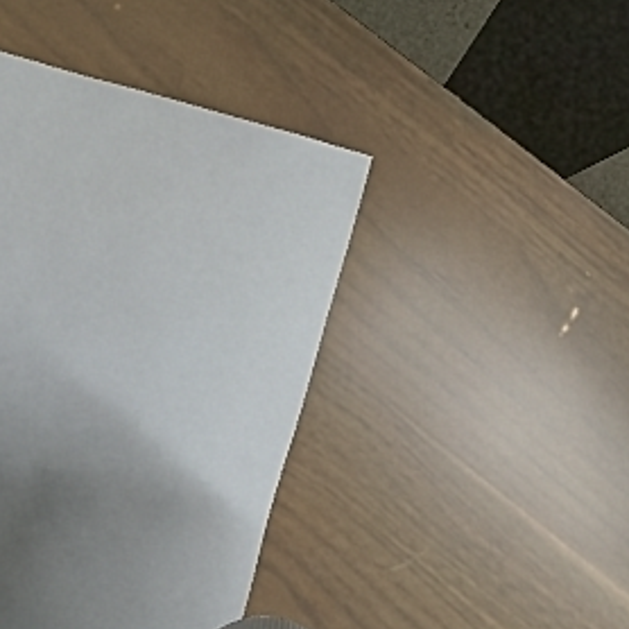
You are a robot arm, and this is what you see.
Question: From the camera's point of view, how much farther is the surface at (x=602, y=1) than the surface at (x=73, y=109)? No need to be exact.
Answer: Approximately 12 centimeters.

Question: Please report the distance between the lens and the surface at (x=247, y=7). No need to be exact.
Answer: Depth: 22 centimeters.

Question: From the surface at (x=369, y=240), how far is the surface at (x=184, y=458)? No need to be exact.
Answer: I'd say 10 centimeters.

Question: Find the distance between the surface at (x=383, y=428) and the camera. No need to be exact.
Answer: 23 centimeters.

Question: Estimate how far from the lens the surface at (x=184, y=458) is. No need to be exact.
Answer: Roughly 22 centimeters.

Question: Please tell me whether the surface at (x=369, y=240) or the surface at (x=507, y=96) is farther from the camera.
Answer: The surface at (x=507, y=96), by depth.

